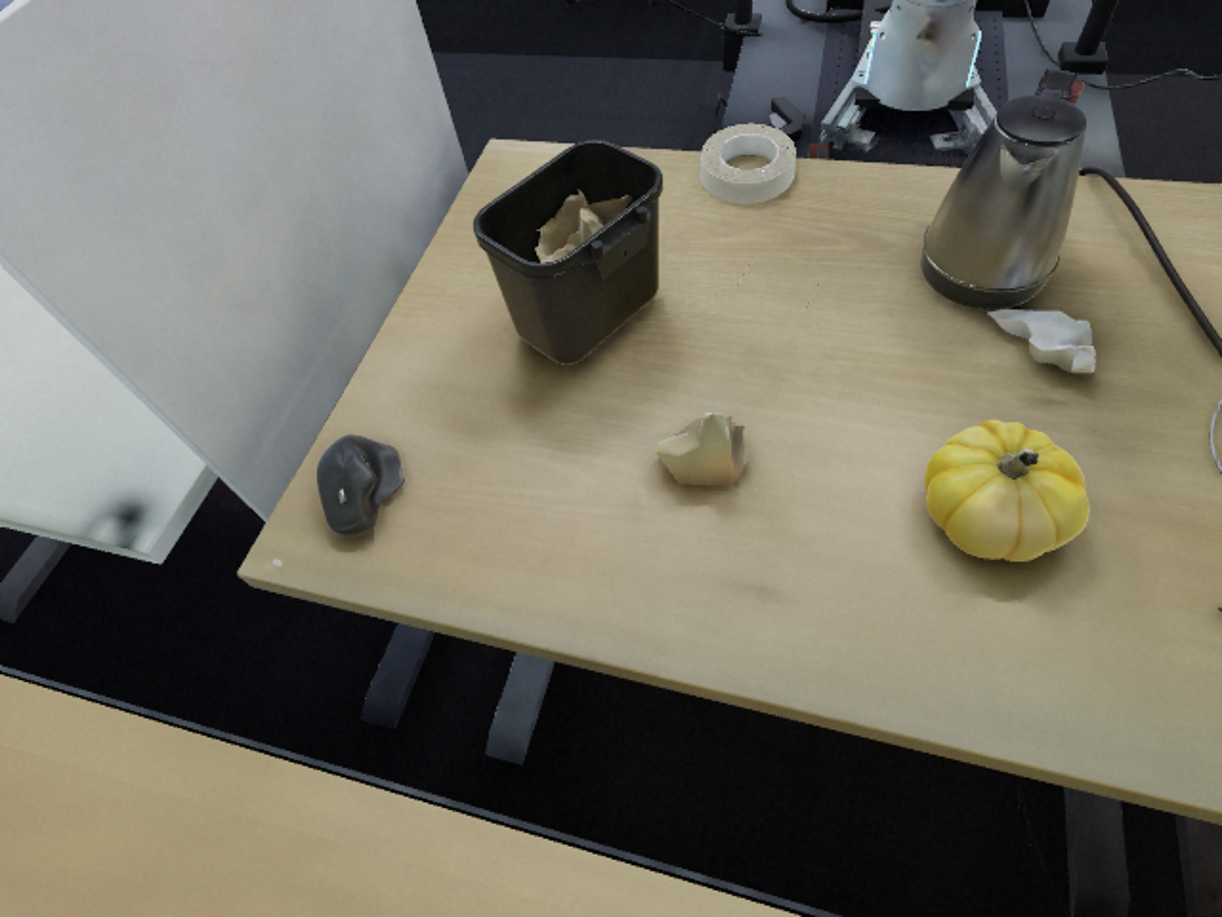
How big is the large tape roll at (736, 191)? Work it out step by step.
True span ≈ 12.3 cm
Edge pixels: (701, 164), (796, 164)
Span in the image = 796 - 701 = 95 px
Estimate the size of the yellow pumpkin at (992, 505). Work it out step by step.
True span ≈ 12.3 cm
Edge pixels: (952, 541), (1058, 447)
Span in the image = sqrt((1058 - 952)^2 + (541 - 447)^2) = 142 px
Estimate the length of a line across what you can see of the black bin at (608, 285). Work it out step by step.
True span ≈ 19.9 cm
Edge pixels: (506, 301), (662, 192)
Span in the image = sqrt((662 - 506)^2 + (301 - 192)^2) = 190 px
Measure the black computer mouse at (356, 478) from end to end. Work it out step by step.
True span ≈ 10.5 cm
Edge pixels: (326, 523), (380, 443)
Span in the image = sqrt((380 - 326)^2 + (523 - 443)^2) = 97 px
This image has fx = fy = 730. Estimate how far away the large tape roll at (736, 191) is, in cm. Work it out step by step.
Depth = focal length * true span / span in the image = 730 * 12.3 / 95 = 94.5 cm
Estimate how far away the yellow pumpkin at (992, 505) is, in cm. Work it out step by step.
Depth = focal length * true span / span in the image = 730 * 12.3 / 142 = 63.2 cm
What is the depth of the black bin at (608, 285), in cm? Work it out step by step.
Depth = focal length * true span / span in the image = 730 * 19.9 / 190 = 76.5 cm
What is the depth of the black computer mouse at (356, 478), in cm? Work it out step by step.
Depth = focal length * true span / span in the image = 730 * 10.5 / 97 = 79.0 cm
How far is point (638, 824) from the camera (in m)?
1.310
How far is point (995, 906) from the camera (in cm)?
118.5
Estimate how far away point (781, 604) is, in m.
0.650
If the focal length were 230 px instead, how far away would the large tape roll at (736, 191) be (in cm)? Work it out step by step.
Depth = focal length * true span / span in the image = 230 * 12.3 / 95 = 29.8 cm
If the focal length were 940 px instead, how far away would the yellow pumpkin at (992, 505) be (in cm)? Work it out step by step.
Depth = focal length * true span / span in the image = 940 * 12.3 / 142 = 81.4 cm
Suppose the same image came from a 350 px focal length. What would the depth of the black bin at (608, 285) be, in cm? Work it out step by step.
Depth = focal length * true span / span in the image = 350 * 19.9 / 190 = 36.7 cm
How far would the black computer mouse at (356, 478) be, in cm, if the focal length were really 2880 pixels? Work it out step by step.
Depth = focal length * true span / span in the image = 2880 * 10.5 / 97 = 311.8 cm
